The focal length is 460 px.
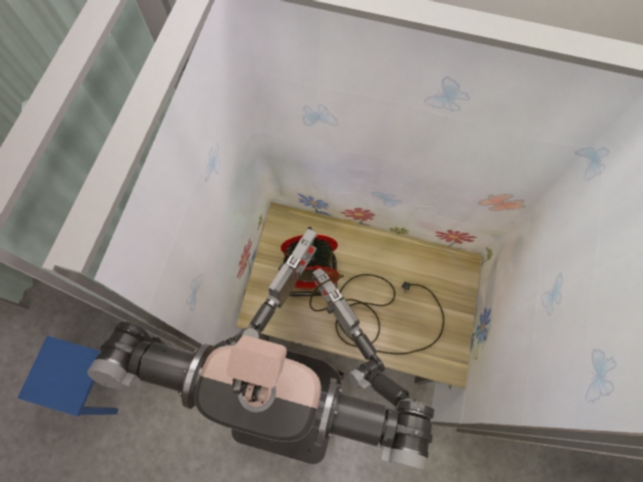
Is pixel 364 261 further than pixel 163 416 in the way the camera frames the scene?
No

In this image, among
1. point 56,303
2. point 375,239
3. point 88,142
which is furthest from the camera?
point 56,303

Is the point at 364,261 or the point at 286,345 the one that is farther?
the point at 286,345

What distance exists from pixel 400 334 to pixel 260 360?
45.14 inches

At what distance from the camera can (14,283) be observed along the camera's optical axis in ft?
8.202

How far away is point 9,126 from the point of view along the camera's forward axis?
2191 mm

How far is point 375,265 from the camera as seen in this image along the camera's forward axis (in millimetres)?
2100

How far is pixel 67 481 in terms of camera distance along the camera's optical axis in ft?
8.018

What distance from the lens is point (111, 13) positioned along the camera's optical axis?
1.019 meters

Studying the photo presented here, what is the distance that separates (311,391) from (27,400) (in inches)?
68.53

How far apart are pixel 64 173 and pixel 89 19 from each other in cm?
35.4

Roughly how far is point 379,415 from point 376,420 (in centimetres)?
1.5

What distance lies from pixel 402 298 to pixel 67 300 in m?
2.022

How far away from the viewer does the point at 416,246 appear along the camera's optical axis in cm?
213.4

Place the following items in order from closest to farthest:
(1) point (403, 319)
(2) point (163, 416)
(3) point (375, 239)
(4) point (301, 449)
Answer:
(1) point (403, 319) → (3) point (375, 239) → (4) point (301, 449) → (2) point (163, 416)

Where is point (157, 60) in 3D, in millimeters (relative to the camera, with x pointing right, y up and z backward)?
(-346, 380, -976)

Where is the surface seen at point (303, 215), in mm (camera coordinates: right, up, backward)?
(-83, 121, -2183)

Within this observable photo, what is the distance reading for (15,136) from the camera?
908 millimetres

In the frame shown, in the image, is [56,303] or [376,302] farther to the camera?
[56,303]

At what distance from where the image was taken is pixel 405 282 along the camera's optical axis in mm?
2050

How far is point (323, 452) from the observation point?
2.285 meters

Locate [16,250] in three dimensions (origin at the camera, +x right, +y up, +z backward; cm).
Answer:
(-66.6, -2.1, -101.0)

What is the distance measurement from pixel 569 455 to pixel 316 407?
209.4 centimetres
